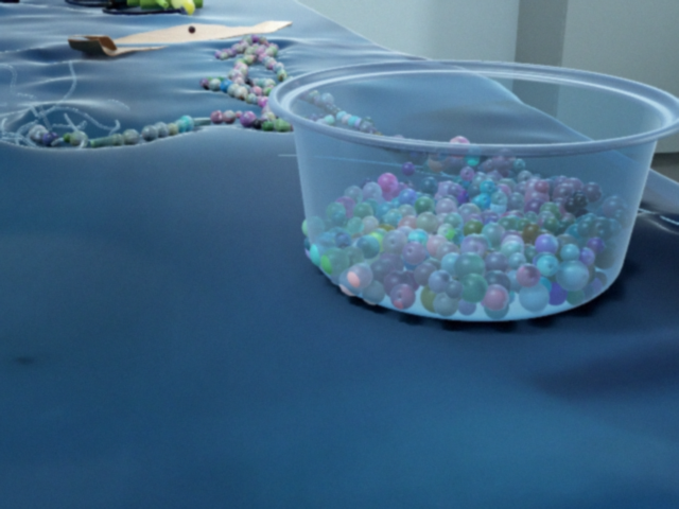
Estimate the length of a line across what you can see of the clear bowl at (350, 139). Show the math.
Actual size ≈ 10.8 cm
Edges: (302, 190), (642, 190)
Size in the image = 642 − 302 = 340 px
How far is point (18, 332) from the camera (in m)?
0.277
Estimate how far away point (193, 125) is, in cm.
51.8
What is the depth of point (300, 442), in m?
0.216
